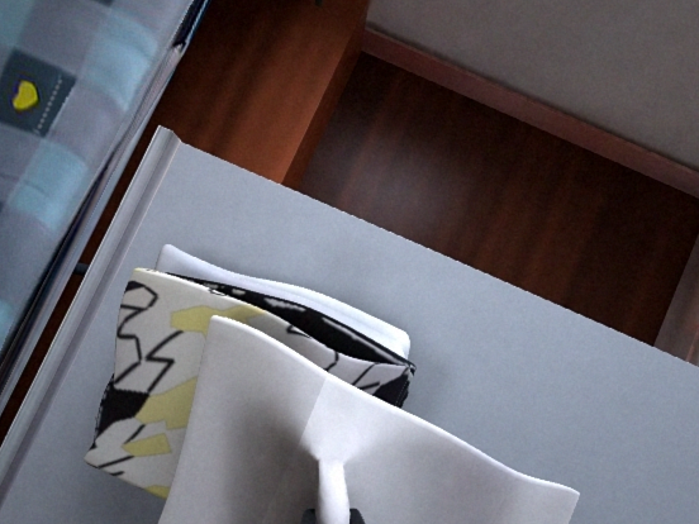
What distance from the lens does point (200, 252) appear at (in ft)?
0.897

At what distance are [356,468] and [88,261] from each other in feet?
3.282

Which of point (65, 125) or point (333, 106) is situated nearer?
point (65, 125)

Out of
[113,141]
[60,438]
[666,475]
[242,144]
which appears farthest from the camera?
[242,144]

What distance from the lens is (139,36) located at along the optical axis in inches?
15.52

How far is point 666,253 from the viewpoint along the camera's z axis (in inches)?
47.13

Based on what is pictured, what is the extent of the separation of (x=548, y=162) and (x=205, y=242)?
1.295 m

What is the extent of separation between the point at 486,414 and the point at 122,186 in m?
1.011

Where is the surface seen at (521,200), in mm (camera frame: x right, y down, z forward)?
(597, -207, 1154)

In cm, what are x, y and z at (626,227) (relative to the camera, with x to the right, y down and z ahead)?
(97.5, -10.6, 119.2)

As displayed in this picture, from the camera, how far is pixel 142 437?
0.526 ft

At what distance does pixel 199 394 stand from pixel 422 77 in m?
1.322

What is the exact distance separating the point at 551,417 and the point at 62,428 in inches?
19.37

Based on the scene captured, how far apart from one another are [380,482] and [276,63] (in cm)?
105.6

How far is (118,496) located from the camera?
22.7cm

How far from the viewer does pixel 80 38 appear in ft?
1.268

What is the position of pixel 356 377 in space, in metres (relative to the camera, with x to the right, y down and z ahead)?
(0.001, 0.075, 0.173)

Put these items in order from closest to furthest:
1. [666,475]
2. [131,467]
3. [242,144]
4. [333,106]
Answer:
[131,467] → [666,475] → [242,144] → [333,106]

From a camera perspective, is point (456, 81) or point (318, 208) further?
point (456, 81)

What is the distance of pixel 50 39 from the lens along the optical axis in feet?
1.253

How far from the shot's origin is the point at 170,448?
16.2 centimetres

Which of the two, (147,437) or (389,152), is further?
(389,152)

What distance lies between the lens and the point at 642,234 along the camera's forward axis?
1.196 meters
